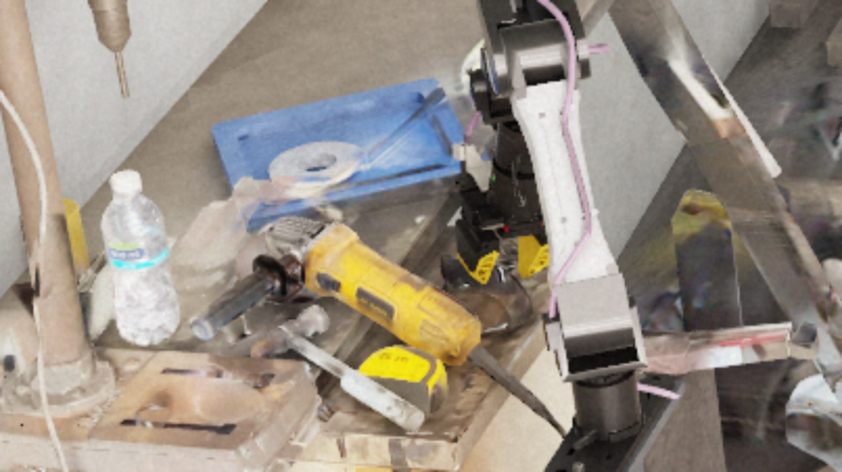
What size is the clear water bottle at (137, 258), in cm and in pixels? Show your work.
Real span: about 15.9 cm
Opposite edges: (126, 198), (154, 344)
Apparent span = sqrt((154 - 126)^2 + (344 - 198)^2) = 149 px
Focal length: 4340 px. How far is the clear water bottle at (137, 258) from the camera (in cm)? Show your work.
Distance from the camera = focal length * real span / apparent span = 4340 * 15.9 / 149 = 463.1 cm
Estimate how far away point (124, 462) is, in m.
4.226
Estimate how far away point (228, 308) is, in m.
4.397
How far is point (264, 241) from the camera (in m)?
4.566
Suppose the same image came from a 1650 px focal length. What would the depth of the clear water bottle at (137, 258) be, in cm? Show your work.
Distance from the camera = focal length * real span / apparent span = 1650 * 15.9 / 149 = 176.1 cm
